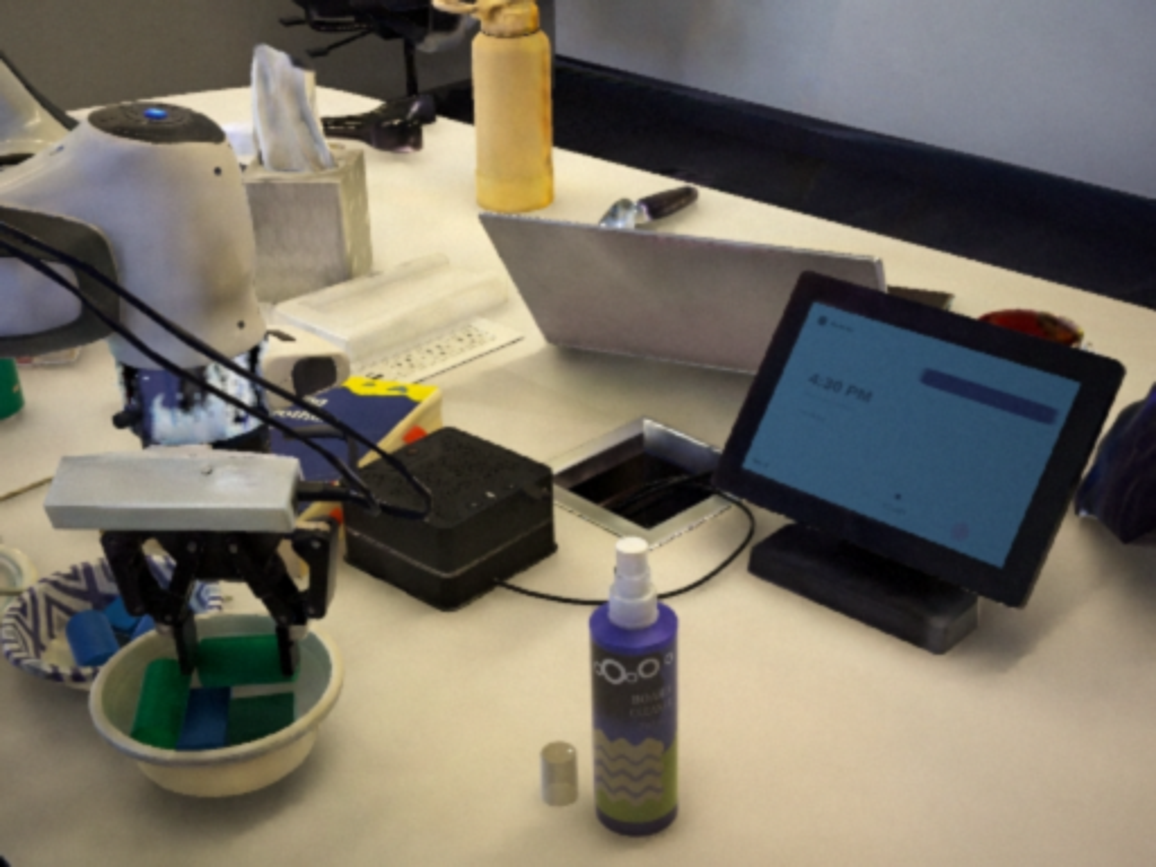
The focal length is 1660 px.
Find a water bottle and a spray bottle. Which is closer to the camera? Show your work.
Water bottle: pixel (511, 80), depth ≈ 187.5 cm
Spray bottle: pixel (649, 775), depth ≈ 95.5 cm
Compare the depths: 95.5 < 187.5
Closer: spray bottle
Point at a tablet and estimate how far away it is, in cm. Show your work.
Position in the image: (935, 506)
Endpoints: (838, 611), (965, 316)
Apparent size = √((965 − 838)² + (611 − 316)²) = 321 px
True size ≈ 22.6 cm
Distance from the camera = focal length × true size / apparent size = 1660 × 22.6 / 321 = 116.9 cm
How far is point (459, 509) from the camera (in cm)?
118.9
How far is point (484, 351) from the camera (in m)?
1.594
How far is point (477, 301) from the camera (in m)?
1.673
